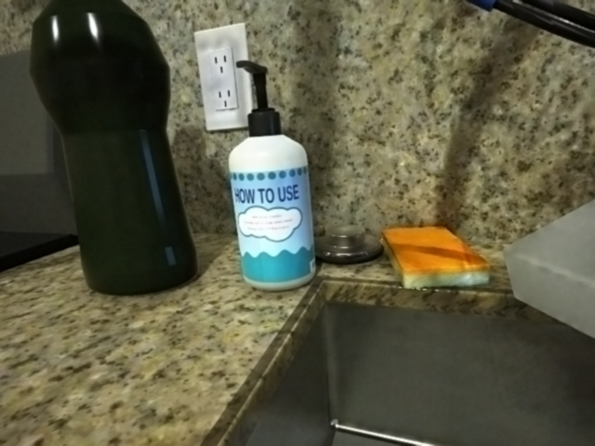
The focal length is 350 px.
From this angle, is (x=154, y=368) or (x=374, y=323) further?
(x=374, y=323)

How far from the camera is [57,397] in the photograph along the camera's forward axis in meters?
0.191

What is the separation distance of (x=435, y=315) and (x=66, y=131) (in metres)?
0.339

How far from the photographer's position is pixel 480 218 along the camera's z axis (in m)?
0.370

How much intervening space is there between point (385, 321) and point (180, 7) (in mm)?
423

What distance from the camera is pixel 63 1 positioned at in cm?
26.0

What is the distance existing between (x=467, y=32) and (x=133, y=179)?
334mm

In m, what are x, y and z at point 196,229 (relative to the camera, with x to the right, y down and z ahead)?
(-0.145, 0.010, 0.496)

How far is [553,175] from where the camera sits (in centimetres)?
33.7

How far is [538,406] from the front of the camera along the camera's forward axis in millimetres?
274

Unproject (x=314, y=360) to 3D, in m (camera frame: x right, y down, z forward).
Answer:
(0.014, 0.115, 0.290)

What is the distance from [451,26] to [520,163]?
14.9 centimetres

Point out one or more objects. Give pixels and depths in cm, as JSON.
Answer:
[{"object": "hand soap bottle", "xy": [265, 186], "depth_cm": 26.9}, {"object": "orange sponge", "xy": [413, 263], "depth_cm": 28.8}, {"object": "round metal stopper", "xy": [335, 242], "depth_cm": 35.9}]

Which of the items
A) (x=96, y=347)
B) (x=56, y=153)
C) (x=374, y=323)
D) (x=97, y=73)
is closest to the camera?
(x=96, y=347)

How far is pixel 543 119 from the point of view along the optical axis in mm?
328

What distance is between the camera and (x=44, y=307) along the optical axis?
301mm

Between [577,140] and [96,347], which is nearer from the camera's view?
[96,347]

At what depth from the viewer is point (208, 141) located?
45.2cm
